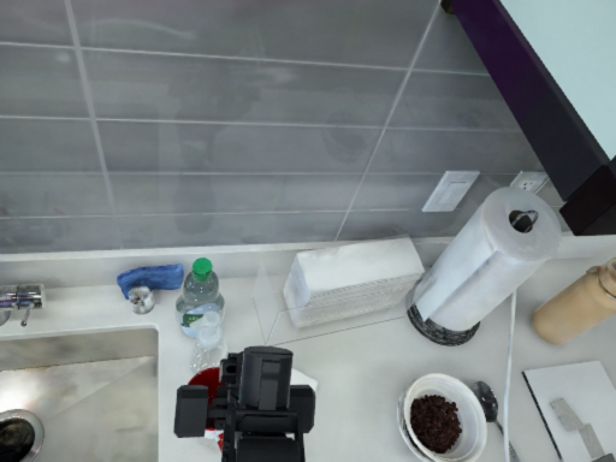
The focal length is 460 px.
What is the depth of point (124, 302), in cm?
88.2
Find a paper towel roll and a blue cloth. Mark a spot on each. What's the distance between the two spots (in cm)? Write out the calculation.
Paper towel roll: pixel (468, 264), depth ≈ 77.5 cm
Blue cloth: pixel (132, 277), depth ≈ 84.0 cm
Offset in the image plane ≈ 58.8 cm
Depth offset = 84.0 − 77.5 = 6.5 cm
Distance = √(offset in the image plane² + depth offset²) = √(58.8² + 6.5²) = 59.2 cm
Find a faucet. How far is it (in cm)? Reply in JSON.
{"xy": [29, 302], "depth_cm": 77.4}
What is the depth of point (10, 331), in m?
0.811
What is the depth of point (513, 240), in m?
0.733
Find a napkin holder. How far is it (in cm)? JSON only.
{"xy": [276, 332], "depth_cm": 84.3}
